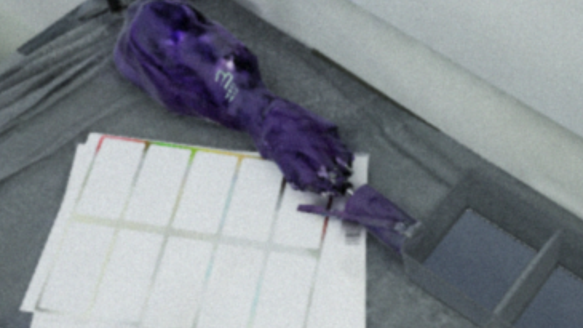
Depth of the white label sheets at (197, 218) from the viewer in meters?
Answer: Approx. 0.897 meters.
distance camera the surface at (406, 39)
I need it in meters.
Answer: Approx. 0.896 meters.
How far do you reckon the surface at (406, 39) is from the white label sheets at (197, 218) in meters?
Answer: Approx. 0.278 meters.
